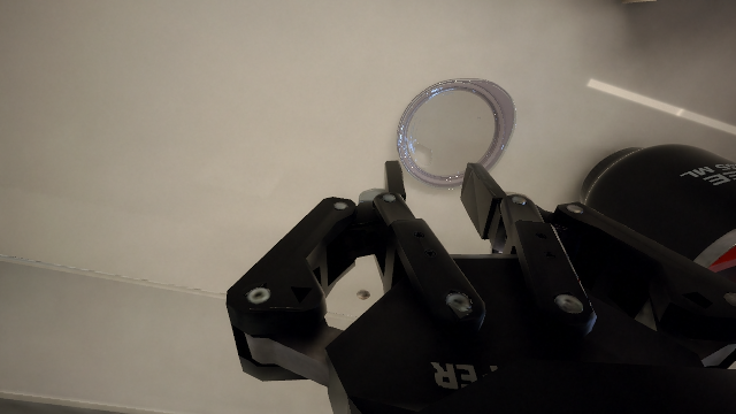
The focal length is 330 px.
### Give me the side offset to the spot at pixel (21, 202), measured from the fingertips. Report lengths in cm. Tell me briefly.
31.2 cm left or so.

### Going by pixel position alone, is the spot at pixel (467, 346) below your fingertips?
Yes.

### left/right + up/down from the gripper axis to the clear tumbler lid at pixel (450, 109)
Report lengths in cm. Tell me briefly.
Move 2.5 cm right and 1.9 cm up.

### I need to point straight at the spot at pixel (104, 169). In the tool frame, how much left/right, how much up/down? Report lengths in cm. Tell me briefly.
Move 23.4 cm left and 2.8 cm down.

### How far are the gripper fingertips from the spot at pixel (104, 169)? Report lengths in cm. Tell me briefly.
I'd put it at 25.0 cm.

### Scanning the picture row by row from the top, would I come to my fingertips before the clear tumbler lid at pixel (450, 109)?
No.

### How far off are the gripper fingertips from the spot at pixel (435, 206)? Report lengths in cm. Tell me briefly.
About 10.7 cm straight-line.

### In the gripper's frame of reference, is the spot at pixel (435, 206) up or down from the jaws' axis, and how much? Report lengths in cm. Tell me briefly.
You'd move 6.2 cm down.

